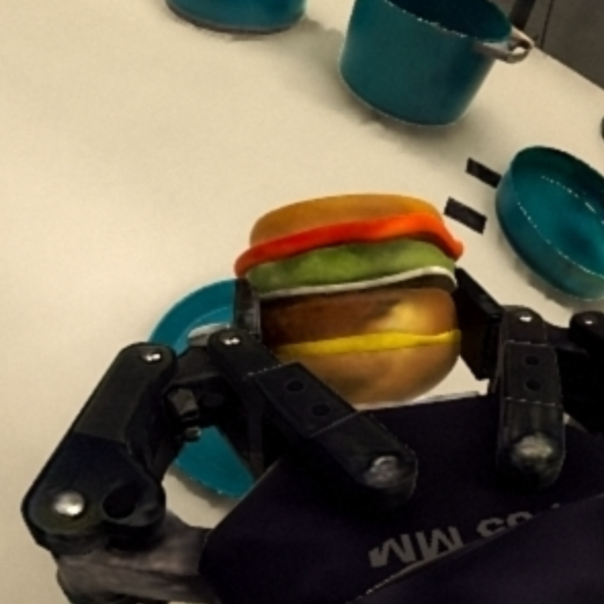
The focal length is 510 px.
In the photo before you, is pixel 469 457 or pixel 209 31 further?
pixel 209 31

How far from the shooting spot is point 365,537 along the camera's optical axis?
0.07 meters

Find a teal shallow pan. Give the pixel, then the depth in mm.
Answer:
(570,232), 314 mm

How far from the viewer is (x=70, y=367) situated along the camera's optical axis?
0.20m

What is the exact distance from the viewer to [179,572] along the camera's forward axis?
7.0 cm

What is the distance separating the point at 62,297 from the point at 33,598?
131mm

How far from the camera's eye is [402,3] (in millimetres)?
350

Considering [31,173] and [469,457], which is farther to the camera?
[31,173]

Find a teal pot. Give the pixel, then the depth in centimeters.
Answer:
(400, 13), 26.9 centimeters

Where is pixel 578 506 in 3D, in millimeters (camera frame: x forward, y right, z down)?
(42, 26, 21)

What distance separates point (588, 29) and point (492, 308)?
0.78 meters

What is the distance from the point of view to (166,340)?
212 mm

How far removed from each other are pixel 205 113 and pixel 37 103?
0.357 feet

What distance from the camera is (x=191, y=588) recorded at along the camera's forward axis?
0.07m

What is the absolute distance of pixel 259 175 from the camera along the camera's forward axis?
0.28 metres

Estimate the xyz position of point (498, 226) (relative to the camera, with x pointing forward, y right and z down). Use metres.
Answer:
(0.304, 0.124, -0.045)

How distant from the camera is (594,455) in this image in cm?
8.2

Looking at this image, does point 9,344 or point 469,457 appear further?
point 9,344

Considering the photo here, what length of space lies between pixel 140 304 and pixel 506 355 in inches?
6.56
